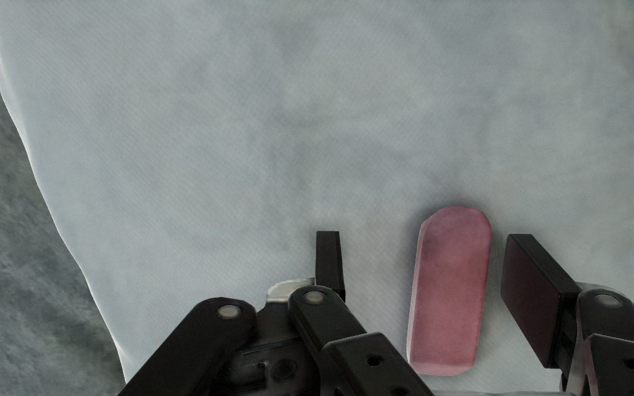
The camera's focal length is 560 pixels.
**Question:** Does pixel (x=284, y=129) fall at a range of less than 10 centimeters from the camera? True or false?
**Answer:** false

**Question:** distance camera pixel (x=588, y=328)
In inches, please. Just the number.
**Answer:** 4.4

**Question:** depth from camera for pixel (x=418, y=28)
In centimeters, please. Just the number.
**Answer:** 15.8

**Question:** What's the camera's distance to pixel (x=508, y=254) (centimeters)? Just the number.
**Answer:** 16.4

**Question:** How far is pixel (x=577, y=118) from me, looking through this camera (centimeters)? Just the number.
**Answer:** 17.2

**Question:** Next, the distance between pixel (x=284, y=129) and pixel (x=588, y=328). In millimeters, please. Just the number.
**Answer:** 94

